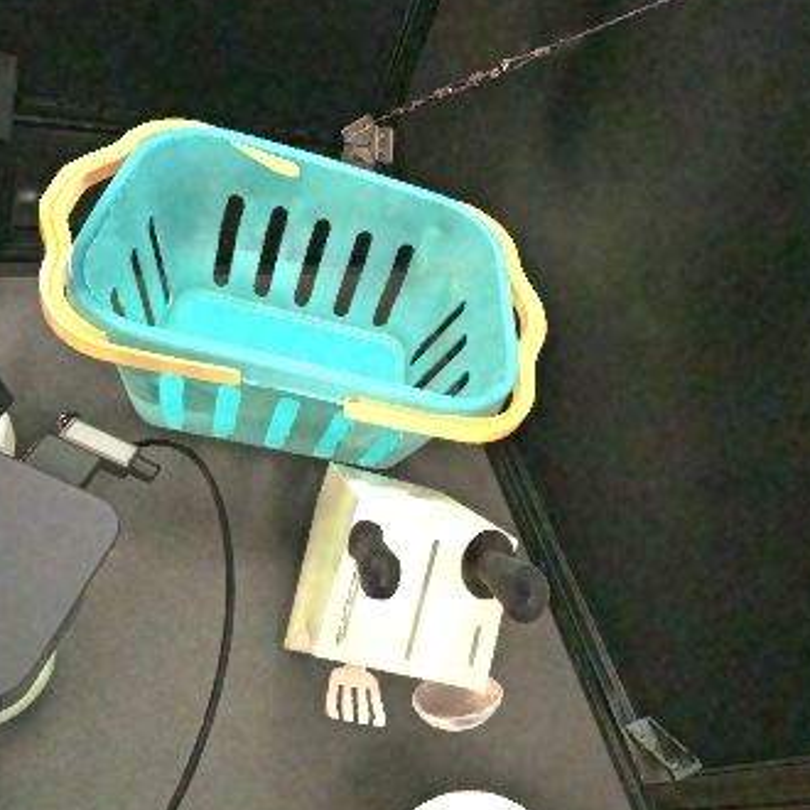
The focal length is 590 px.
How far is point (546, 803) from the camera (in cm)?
32.2
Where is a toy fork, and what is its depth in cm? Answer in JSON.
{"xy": [362, 681], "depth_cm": 26.0}
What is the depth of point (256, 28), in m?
0.530
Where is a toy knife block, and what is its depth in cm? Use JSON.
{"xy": [440, 644], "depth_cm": 25.0}
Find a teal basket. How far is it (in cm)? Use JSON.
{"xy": [271, 371], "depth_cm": 28.3}
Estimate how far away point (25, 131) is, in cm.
51.3
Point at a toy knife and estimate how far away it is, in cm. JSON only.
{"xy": [369, 536], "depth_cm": 22.8}
